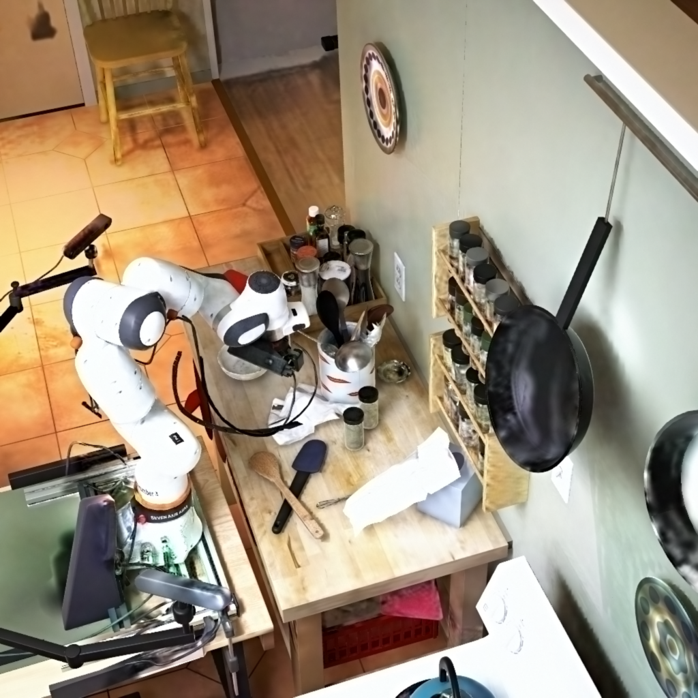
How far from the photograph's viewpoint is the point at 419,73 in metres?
2.566

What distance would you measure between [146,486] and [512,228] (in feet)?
3.149

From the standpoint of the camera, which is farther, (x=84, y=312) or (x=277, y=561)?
(x=277, y=561)

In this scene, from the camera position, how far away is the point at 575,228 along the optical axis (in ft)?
6.510

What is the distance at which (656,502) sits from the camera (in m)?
1.719

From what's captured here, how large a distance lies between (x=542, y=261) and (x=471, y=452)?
0.626 m

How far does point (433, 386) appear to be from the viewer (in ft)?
8.841

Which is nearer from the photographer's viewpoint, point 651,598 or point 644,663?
point 651,598

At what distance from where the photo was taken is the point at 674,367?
5.790ft

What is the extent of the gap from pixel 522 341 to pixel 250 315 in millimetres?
744

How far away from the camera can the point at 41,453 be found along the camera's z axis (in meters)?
4.193

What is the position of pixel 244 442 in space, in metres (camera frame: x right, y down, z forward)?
(-0.256, 0.228, 2.963)

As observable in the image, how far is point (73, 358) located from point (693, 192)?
334.0 cm

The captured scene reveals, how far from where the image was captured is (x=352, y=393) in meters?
2.990

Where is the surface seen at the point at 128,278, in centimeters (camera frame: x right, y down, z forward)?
(-42.8, -13.7, 234.7)

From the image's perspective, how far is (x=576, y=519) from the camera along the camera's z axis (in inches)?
90.61

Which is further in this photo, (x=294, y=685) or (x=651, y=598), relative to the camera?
(x=294, y=685)

